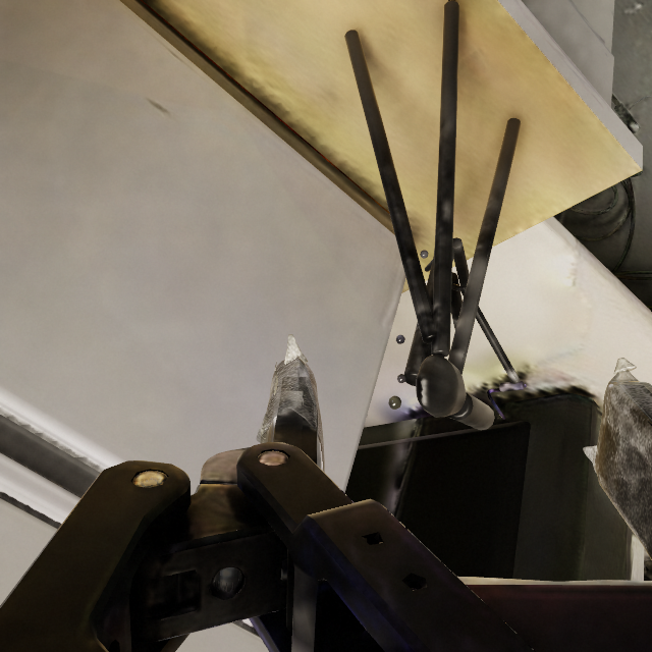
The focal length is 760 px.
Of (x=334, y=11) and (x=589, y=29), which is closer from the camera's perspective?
(x=334, y=11)

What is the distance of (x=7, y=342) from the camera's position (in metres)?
0.358

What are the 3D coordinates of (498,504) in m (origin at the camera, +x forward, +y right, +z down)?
(0.958, 0.217, 0.225)

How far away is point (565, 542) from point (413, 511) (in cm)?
21.7

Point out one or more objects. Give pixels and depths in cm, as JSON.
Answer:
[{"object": "small black tripod", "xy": [443, 393], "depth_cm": 38.9}]

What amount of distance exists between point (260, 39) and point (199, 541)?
0.484 metres

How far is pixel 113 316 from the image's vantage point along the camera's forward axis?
399 millimetres

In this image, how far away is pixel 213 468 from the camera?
0.417 ft

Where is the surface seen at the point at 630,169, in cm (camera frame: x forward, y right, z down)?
(53.2, 21.2, -10.9)

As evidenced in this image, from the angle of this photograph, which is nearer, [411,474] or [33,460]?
[33,460]

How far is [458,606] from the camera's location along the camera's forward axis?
3.25 inches

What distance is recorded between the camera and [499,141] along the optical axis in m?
0.543

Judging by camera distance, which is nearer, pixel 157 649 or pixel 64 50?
pixel 157 649

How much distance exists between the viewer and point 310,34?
0.519m

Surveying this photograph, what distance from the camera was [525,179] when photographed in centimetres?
56.2

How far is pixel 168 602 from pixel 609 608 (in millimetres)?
60

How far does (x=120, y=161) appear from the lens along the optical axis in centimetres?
43.9

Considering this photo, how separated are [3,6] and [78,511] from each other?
0.409m
